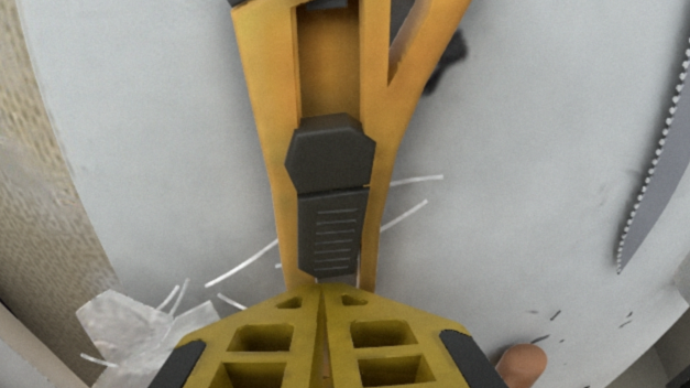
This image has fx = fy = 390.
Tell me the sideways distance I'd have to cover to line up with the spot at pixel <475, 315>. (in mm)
55 millimeters to the right

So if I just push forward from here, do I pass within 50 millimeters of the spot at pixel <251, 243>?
Yes

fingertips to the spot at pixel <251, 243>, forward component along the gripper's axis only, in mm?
12 millimeters

